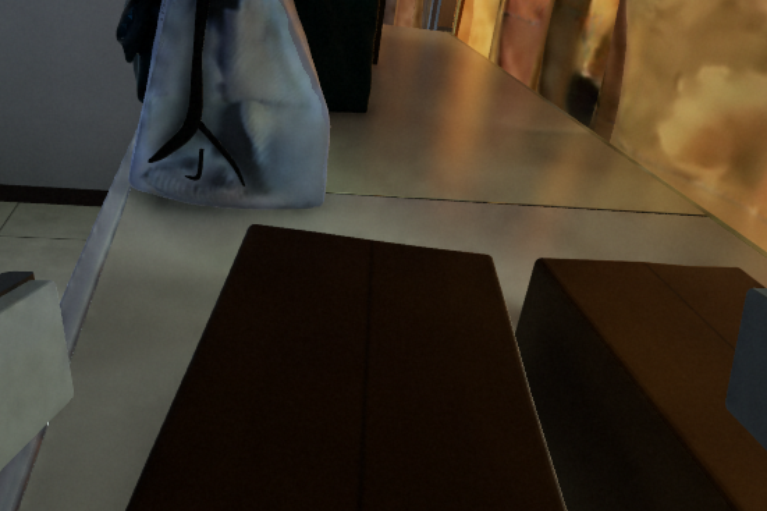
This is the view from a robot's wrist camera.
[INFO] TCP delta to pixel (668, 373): right: 7 centimetres, down: 4 centimetres and forward: 8 centimetres
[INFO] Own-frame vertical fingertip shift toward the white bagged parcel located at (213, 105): up
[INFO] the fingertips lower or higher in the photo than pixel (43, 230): lower
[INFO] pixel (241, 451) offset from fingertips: left: 3 centimetres, down: 4 centimetres and forward: 3 centimetres
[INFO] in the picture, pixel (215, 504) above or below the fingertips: below
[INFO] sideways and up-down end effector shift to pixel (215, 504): left: 3 centimetres and down: 4 centimetres
